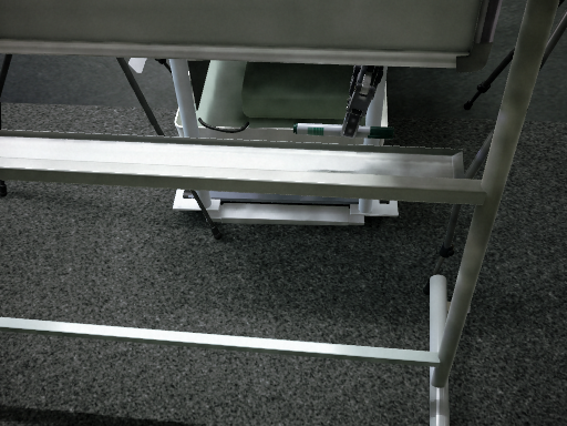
the green capped marker at x=337, y=132 depth value = 0.9 m.
camera-nearest of the point at x=227, y=378 and the point at x=390, y=172 = The point at x=390, y=172.
depth to the point at x=121, y=391 = 1.5 m.
foreground pick, the point at x=94, y=40 vs the point at x=145, y=366 = The point at x=94, y=40.
camera range to the point at x=210, y=384 = 1.4 m.
the point at x=206, y=419 z-depth = 1.4 m.
Distance (the green capped marker at x=337, y=132, the point at x=94, y=40) = 0.3 m.
